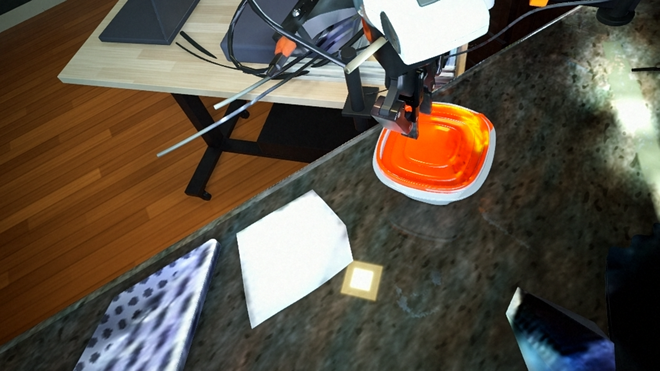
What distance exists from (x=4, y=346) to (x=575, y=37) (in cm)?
115.7

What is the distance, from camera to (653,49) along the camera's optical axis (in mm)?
720

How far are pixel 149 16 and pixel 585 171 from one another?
1255 mm

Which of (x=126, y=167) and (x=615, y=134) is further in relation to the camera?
(x=126, y=167)

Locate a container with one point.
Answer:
[461,194]

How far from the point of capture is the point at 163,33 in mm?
1137

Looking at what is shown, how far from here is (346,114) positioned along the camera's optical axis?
911 millimetres

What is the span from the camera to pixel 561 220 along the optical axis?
590 millimetres

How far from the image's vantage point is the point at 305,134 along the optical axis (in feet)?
5.622

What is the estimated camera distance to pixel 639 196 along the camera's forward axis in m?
0.587

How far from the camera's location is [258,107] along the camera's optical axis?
2.133 metres

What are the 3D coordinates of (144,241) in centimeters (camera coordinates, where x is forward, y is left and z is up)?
(182.1, 85.1, -25.5)

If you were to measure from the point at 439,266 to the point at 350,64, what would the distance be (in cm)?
37.5

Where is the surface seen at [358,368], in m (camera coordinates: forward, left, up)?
(0.538, -0.038, -0.247)

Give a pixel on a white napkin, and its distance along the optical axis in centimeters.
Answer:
(276,243), 65.6 centimeters

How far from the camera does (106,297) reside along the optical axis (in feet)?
2.180

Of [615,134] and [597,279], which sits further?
[615,134]

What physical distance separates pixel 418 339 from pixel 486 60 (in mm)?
550

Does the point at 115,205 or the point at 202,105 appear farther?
the point at 115,205

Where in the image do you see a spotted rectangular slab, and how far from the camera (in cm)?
(140, 319), 60.8 cm

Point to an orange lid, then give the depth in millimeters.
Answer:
[434, 165], 571 millimeters
